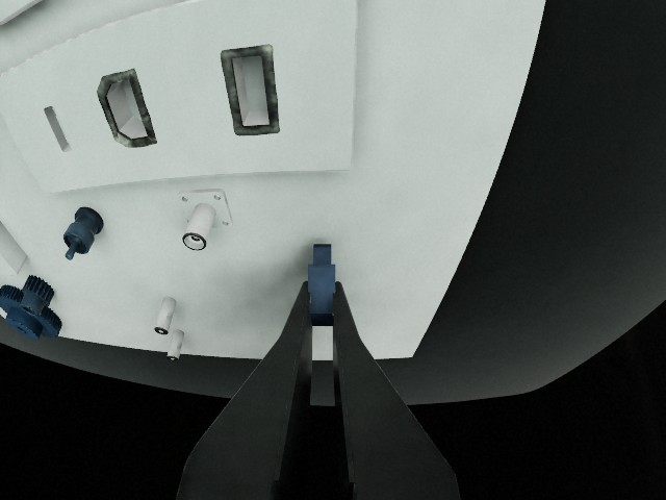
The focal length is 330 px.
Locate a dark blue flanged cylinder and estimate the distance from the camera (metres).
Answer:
(75, 236), 0.102 metres

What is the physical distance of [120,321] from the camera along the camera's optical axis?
182mm

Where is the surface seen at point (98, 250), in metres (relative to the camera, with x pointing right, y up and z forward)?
(-0.111, 0.000, 0.128)

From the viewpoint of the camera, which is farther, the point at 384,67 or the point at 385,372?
the point at 385,372

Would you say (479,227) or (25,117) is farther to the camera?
(479,227)

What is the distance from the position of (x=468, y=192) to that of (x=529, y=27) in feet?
0.195

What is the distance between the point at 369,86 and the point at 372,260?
0.241 feet

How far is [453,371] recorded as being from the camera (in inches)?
10.57

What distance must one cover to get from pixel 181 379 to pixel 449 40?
0.344 m

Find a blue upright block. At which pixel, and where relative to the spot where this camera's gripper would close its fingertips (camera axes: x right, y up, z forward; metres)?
[325,309], offset (0.001, -0.004, -0.011)

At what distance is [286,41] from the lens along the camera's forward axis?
6.2cm

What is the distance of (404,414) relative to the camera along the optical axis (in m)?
0.067

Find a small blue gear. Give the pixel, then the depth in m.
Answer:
(34,302), 0.140 m

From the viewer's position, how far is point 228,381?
285 mm

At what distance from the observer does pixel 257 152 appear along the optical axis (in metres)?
0.085

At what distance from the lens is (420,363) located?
246mm

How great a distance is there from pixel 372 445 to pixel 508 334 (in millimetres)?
199

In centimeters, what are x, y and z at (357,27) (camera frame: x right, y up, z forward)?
(0.6, 5.4, 6.7)

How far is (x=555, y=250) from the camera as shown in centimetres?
14.1

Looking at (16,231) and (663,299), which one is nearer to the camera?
(16,231)
